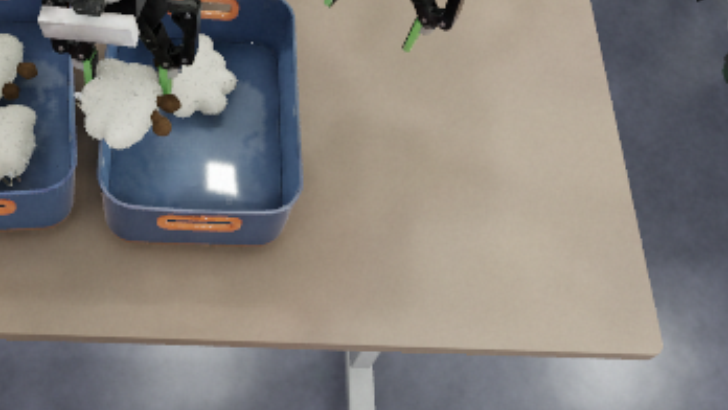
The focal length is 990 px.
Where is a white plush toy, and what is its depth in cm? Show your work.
Location: (124, 95)
Edges: (86, 84), (171, 126)
Size in pixels = √((171 - 86)² + (126 - 84)²) = 95 px
Actual size ≈ 8.8 cm
Distance = focal length · actual size / size in pixels = 990 · 8.8 / 95 = 91.7 cm
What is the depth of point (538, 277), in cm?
108.8
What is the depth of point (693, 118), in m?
2.427
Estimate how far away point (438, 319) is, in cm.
104.1
